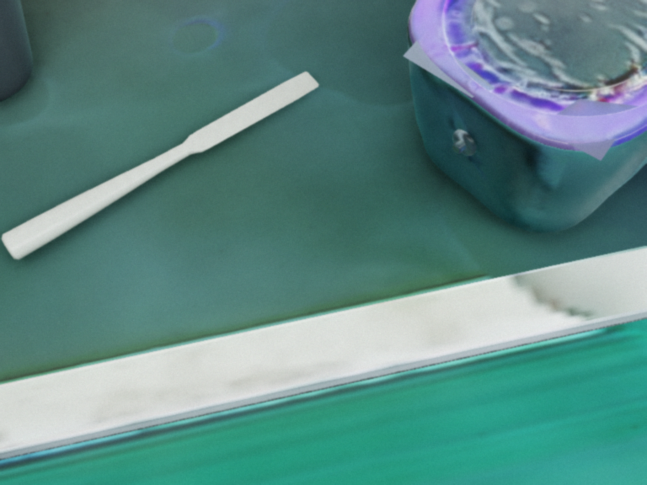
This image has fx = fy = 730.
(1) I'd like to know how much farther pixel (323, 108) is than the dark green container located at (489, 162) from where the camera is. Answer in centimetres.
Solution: 10.7 centimetres.
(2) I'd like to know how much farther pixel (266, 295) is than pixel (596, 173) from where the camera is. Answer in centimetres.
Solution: 6.6 centimetres.
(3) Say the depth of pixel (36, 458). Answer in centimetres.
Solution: 40.1 centimetres.
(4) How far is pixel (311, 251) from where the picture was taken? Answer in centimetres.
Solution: 44.4 centimetres.
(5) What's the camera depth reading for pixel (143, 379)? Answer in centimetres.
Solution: 41.1 centimetres.
